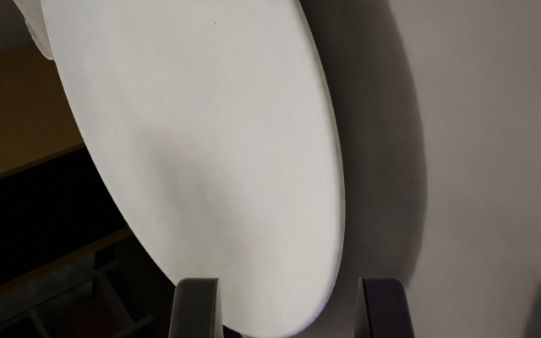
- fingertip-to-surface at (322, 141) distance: 33 millimetres.
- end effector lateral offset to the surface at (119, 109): Left: 52 millimetres.
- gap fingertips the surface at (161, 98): 87 millimetres.
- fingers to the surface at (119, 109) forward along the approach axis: 103 millimetres.
